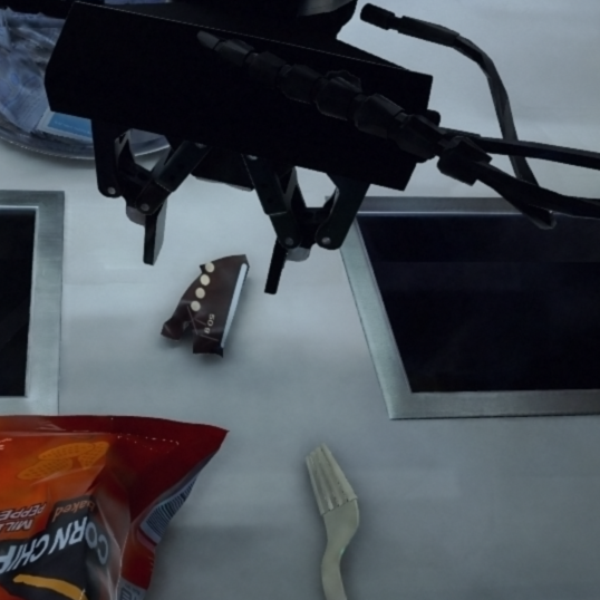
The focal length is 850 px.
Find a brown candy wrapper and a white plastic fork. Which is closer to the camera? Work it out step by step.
Brown candy wrapper: pixel (203, 303), depth ≈ 49.6 cm
White plastic fork: pixel (342, 534), depth ≈ 40.7 cm
Depths: 40.7 < 49.6
Answer: white plastic fork
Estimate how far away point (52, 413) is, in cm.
45.2
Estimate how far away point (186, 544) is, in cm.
41.0
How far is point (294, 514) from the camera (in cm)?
42.6
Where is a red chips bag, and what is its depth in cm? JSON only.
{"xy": [31, 573], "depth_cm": 31.6}
